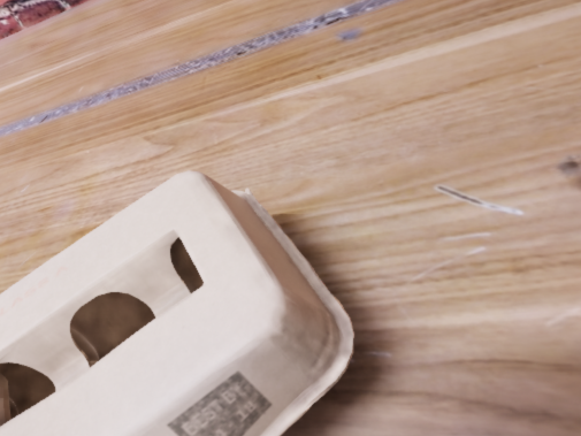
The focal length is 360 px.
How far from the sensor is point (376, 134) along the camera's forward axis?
22.4 cm

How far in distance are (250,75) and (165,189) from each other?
0.607ft

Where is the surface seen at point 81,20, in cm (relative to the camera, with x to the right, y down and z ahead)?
(-29.5, -27.1, 50.2)

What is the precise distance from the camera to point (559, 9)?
0.237 meters

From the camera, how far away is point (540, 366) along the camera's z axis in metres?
0.136

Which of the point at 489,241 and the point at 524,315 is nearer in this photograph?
the point at 524,315

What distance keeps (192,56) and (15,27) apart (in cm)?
45.5

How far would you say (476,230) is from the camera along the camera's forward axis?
0.566 feet

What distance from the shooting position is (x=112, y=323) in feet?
0.570

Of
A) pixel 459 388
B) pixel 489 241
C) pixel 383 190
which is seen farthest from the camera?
pixel 383 190

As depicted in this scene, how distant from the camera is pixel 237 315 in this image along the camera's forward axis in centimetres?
10.4

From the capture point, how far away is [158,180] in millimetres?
261

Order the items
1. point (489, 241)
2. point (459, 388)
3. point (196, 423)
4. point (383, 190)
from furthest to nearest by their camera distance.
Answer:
point (383, 190)
point (489, 241)
point (459, 388)
point (196, 423)

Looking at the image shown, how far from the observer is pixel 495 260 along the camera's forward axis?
0.533ft

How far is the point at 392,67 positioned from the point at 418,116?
0.051 m

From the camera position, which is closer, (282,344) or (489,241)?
(282,344)

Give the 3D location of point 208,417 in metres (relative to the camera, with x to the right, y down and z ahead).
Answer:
(-0.024, 0.058, 0.099)

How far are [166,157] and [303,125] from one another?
10.7 centimetres

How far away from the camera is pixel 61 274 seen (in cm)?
13.6

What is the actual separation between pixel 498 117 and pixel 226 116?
17.7 centimetres

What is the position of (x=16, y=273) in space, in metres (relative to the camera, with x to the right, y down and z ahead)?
(-0.203, 0.042, 0.250)

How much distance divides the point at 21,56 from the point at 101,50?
0.589 feet

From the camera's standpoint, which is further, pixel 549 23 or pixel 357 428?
pixel 549 23
